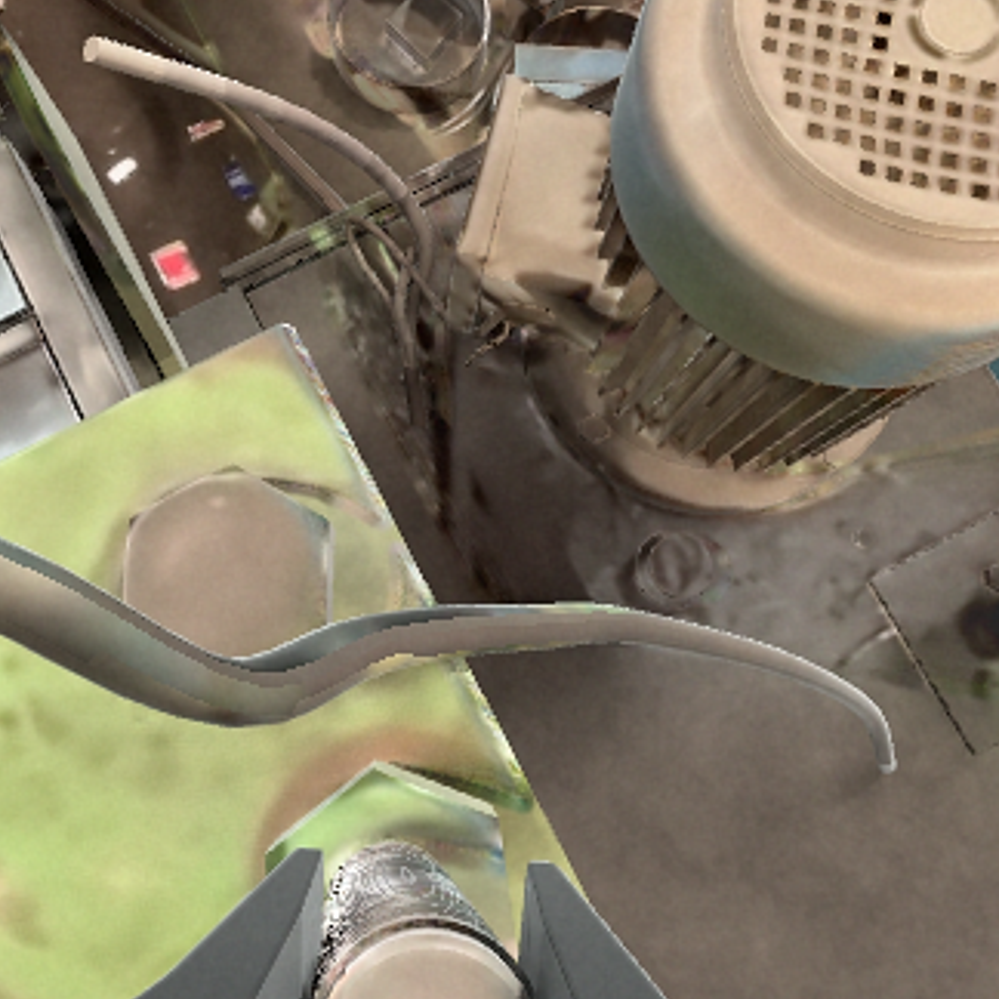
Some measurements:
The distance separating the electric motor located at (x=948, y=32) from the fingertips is 14.7 inches.
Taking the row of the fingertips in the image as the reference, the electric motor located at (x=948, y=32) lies above it.
